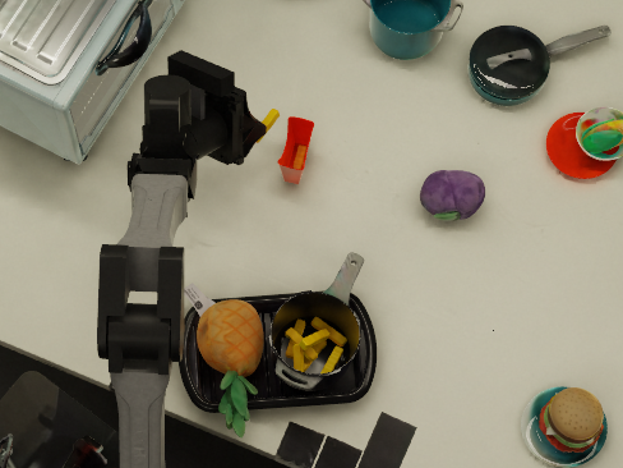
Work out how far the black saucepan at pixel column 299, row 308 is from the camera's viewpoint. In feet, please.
6.5
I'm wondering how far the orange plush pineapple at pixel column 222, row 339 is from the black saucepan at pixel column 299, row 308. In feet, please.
0.4
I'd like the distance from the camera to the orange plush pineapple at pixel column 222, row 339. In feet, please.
6.3
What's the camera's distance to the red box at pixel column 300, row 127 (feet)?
6.8
